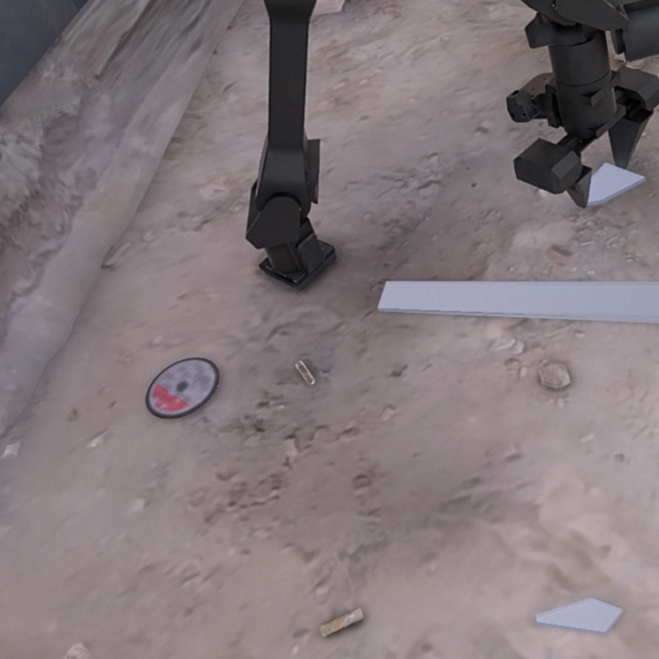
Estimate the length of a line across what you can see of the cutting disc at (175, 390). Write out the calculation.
True size ~ 7.9 cm
Edge pixels: (145, 406), (218, 370)
Size in the image = sqrt((218 - 145)**2 + (406 - 370)**2) = 81 px
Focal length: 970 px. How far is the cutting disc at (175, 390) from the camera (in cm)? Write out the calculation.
Distance from the camera = focal length * true size / size in the image = 970 * 7.9 / 81 = 94.6 cm
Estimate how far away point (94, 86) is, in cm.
123.8
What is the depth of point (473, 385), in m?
0.914
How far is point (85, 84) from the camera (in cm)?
122.2
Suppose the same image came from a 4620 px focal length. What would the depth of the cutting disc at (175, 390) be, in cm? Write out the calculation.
Distance from the camera = focal length * true size / size in the image = 4620 * 7.9 / 81 = 450.6 cm
